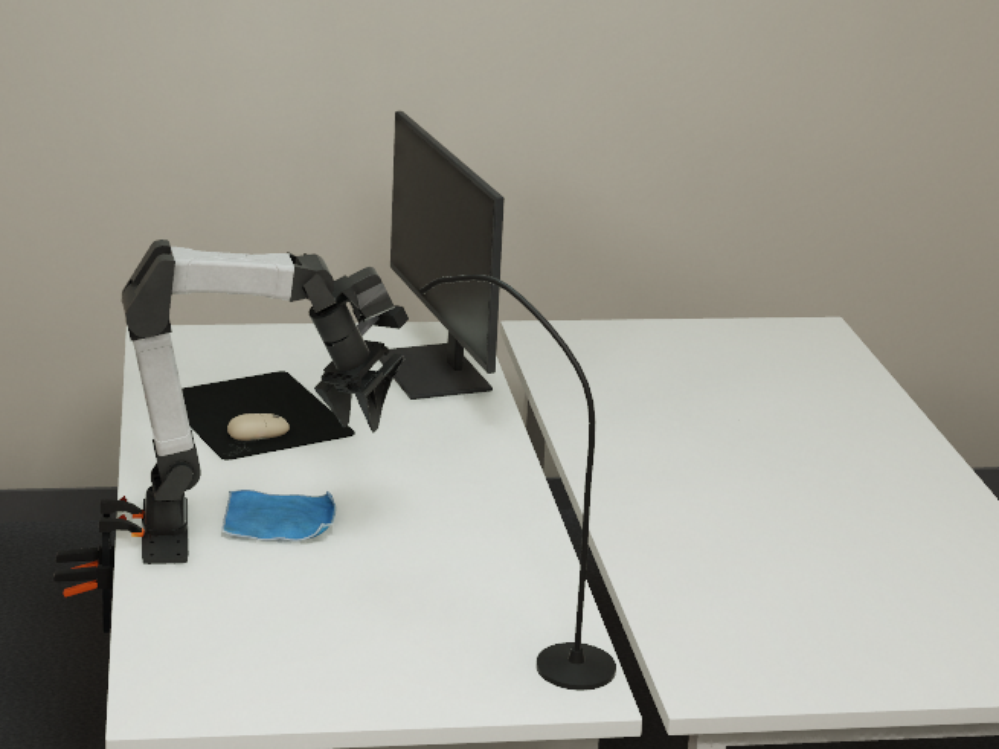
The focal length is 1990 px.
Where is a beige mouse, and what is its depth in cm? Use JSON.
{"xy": [253, 423], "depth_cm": 338.3}
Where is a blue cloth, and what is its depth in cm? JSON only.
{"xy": [290, 508], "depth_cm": 315.1}
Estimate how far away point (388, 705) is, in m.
2.635
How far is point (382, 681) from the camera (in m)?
2.691
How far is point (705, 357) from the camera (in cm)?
380.9
